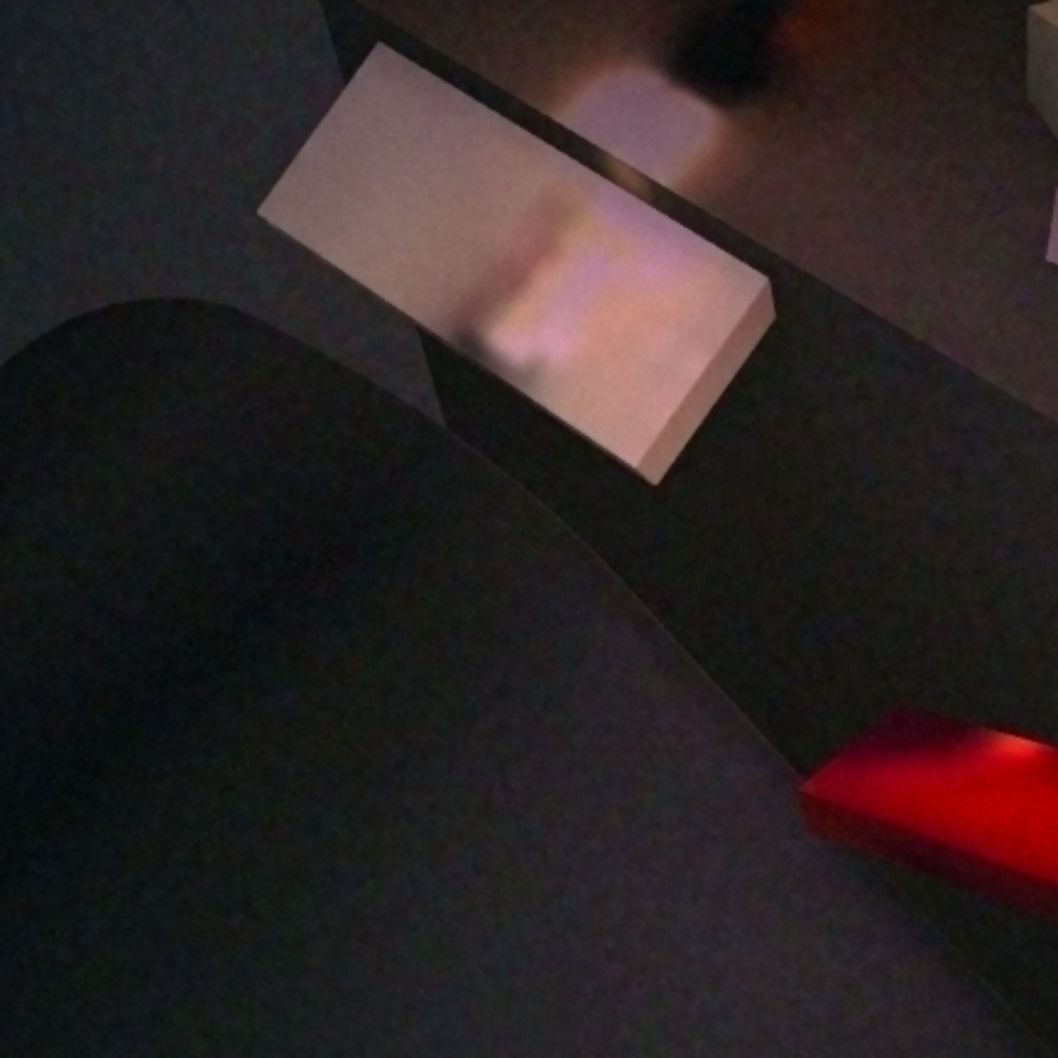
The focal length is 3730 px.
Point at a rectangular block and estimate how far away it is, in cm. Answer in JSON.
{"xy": [574, 302], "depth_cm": 89.2}
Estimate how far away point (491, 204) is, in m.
0.908
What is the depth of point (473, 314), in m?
0.900
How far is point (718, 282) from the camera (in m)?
0.880
